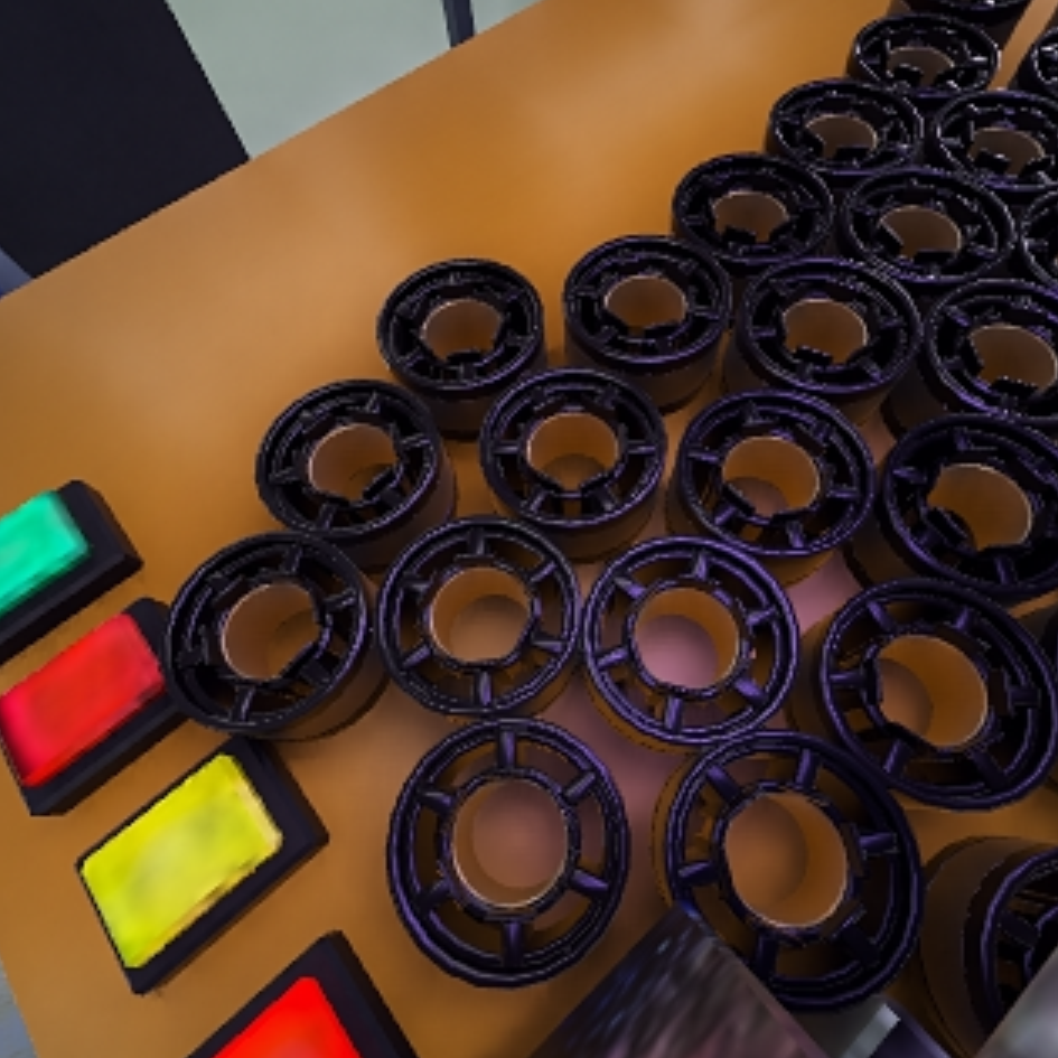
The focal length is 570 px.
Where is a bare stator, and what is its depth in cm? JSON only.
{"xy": [864, 125], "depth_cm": 10.2}
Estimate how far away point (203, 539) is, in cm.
9.1
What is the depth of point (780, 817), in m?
0.072
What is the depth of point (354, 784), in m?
0.076
